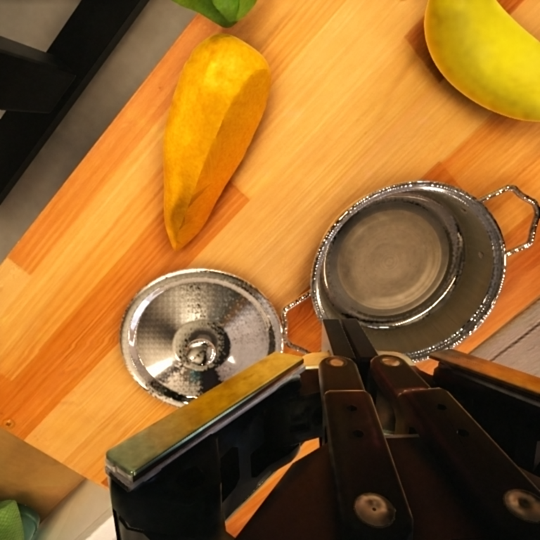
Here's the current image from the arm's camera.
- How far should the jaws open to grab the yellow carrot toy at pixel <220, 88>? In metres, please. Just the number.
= 0.04
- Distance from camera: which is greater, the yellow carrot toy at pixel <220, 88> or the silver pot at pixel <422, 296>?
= silver pot
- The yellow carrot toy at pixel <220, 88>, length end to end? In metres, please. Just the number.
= 0.09
